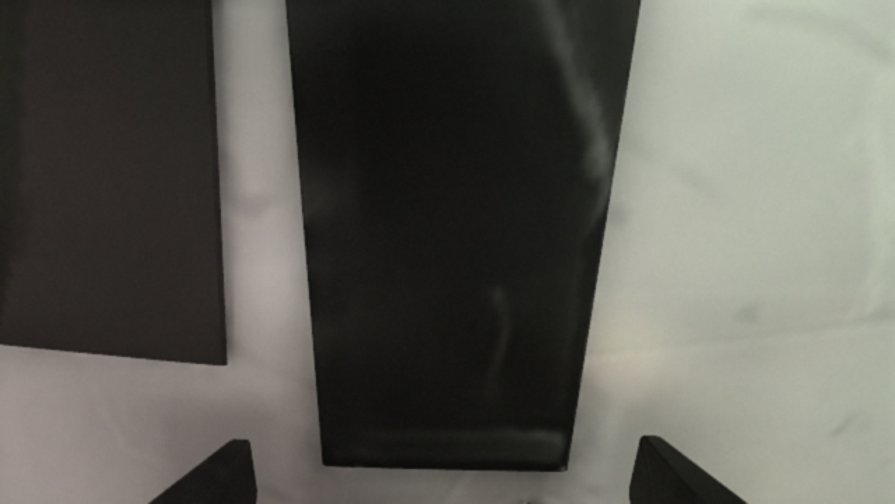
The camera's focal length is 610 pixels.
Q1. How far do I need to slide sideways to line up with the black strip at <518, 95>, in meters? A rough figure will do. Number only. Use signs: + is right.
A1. 0.01

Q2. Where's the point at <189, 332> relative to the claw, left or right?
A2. left

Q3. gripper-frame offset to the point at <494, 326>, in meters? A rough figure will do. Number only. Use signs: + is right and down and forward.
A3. (0.01, -0.02, 0.01)

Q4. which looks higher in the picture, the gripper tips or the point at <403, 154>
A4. the point at <403, 154>

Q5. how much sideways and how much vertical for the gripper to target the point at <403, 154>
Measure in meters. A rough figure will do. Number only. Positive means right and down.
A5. (-0.01, -0.05)

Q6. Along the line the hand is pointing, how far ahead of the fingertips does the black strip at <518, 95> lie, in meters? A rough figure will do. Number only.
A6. 0.01

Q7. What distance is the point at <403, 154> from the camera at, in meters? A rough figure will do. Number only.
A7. 0.09

